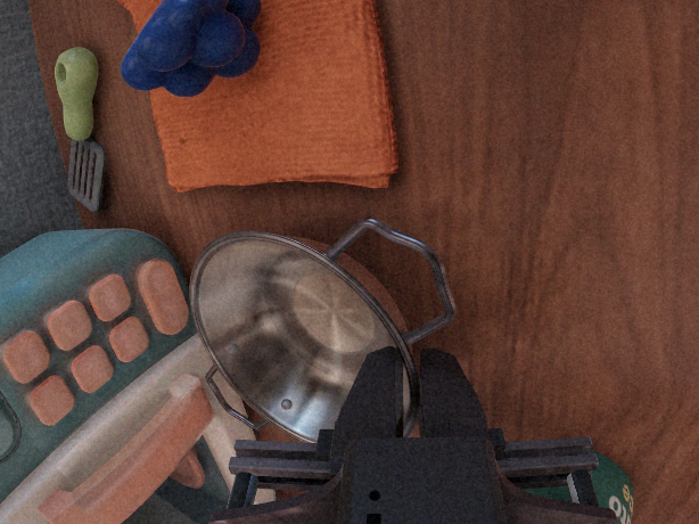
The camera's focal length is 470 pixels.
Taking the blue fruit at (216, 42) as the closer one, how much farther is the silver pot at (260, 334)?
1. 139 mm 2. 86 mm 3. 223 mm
2

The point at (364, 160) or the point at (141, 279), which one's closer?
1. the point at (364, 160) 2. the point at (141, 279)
1

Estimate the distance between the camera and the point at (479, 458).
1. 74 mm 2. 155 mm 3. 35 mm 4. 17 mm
1

